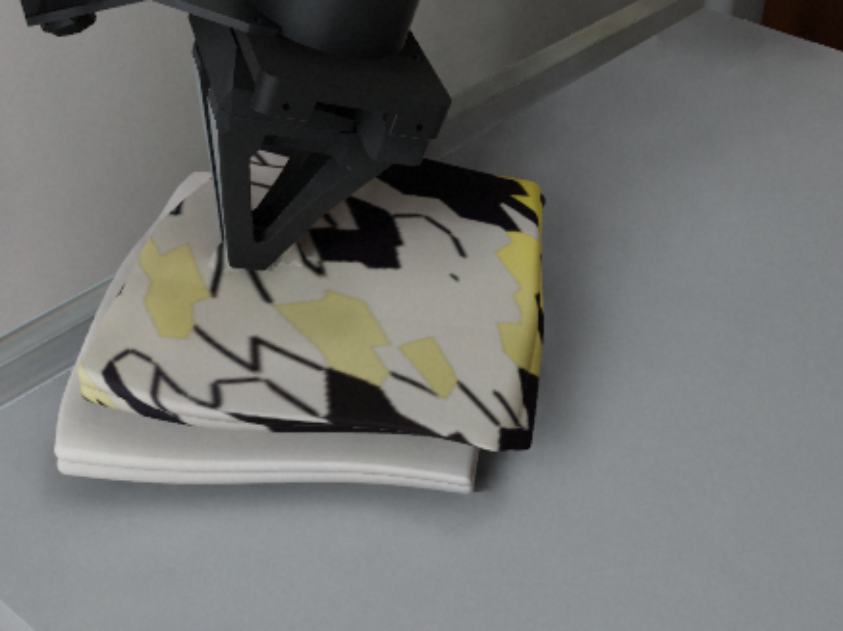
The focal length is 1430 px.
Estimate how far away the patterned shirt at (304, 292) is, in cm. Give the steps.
Actual span ≈ 15.3 cm
Endpoints: (127, 279), (543, 311)
Span in pixels = √((543 − 127)² + (311 − 279)²) = 417 px
Distance = focal length × actual span / span in pixels = 1430 × 15.3 / 417 = 52.5 cm
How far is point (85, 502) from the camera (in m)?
0.492
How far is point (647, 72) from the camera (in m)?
0.795
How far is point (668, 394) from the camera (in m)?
0.552
